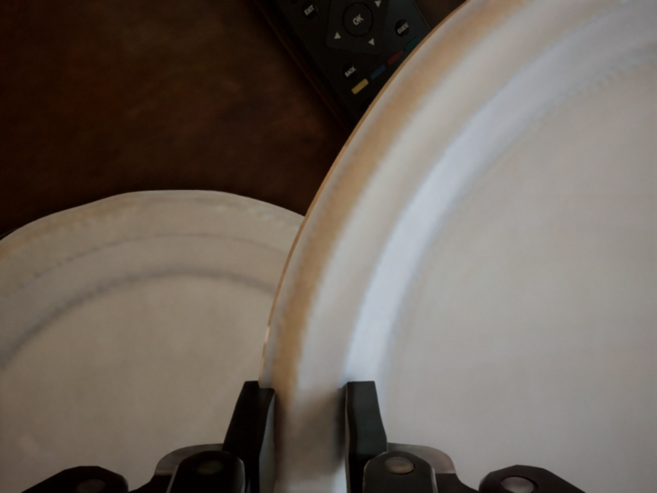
What distance is the surface at (392, 481) from the camera at?
114 mm.
Give me the range from the camera to the surface at (18, 223).
307 mm.
What distance is the surface at (59, 245) from the camera at?
284 mm.
